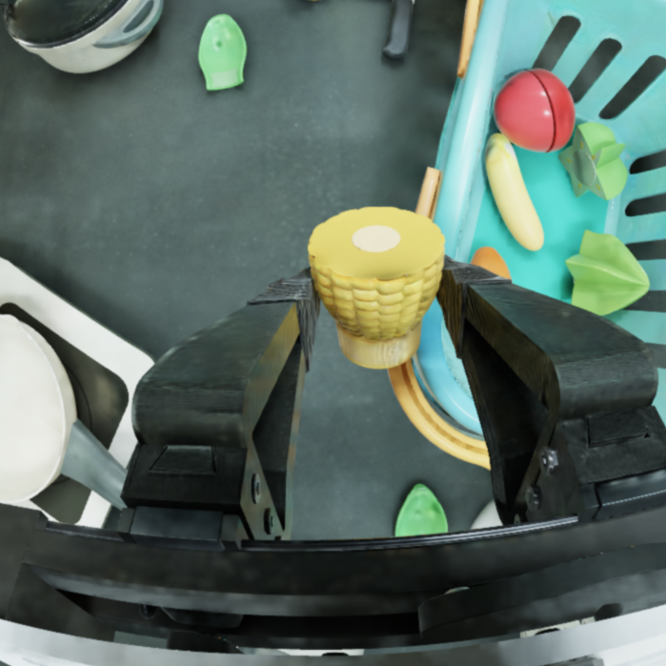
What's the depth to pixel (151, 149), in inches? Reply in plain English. The depth of pixel (151, 149) is 12.2 inches.
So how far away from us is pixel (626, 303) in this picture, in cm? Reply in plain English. Pixel (626, 303) appears at a camera distance of 26.4 centimetres.
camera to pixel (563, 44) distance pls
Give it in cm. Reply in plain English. Pixel (563, 44) lies at roughly 30.4 centimetres from the camera.
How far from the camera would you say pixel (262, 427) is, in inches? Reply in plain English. Measured from the camera, pixel (262, 427) is 4.6 inches away.
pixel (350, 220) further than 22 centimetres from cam no
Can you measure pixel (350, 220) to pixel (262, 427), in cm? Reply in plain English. The distance from pixel (350, 220) to pixel (262, 427) is 6.6 centimetres.
